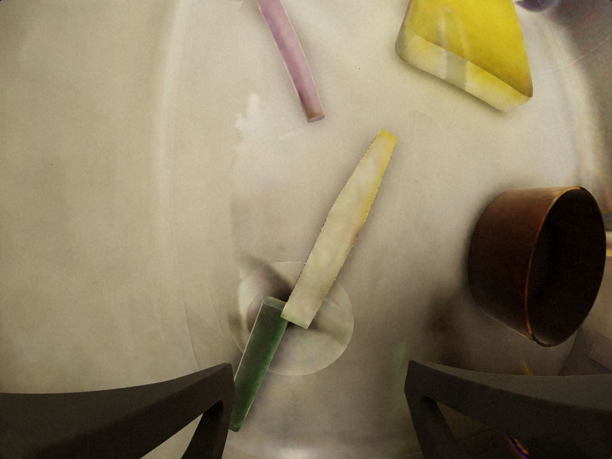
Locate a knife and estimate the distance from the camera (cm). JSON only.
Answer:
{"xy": [358, 202], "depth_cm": 9.7}

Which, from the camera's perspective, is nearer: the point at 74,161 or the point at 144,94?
the point at 74,161

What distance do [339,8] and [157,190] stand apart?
0.147 meters

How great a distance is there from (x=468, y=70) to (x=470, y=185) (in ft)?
0.200

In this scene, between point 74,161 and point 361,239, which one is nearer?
point 74,161

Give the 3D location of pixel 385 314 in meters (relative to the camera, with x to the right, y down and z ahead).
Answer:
(0.041, 0.044, 0.127)

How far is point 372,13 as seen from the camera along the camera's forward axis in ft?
0.380

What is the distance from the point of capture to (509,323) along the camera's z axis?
0.299 ft

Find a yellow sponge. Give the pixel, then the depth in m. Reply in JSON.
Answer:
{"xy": [484, 43], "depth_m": 0.089}

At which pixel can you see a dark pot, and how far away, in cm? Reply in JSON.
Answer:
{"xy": [563, 258], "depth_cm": 10.5}

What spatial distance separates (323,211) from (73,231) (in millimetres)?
110

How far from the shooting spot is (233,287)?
129mm

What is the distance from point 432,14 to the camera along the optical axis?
0.090 meters

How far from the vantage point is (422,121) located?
120 millimetres

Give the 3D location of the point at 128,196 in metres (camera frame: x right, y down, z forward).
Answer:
(-0.083, -0.016, 0.104)

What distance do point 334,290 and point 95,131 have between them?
0.433 ft

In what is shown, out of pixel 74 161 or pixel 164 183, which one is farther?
pixel 164 183

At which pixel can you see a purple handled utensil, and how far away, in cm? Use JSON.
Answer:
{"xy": [314, 107], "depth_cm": 11.3}

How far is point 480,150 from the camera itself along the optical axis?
119mm

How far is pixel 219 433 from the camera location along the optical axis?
0.059 meters

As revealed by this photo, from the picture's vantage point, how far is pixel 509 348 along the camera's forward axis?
12.6cm
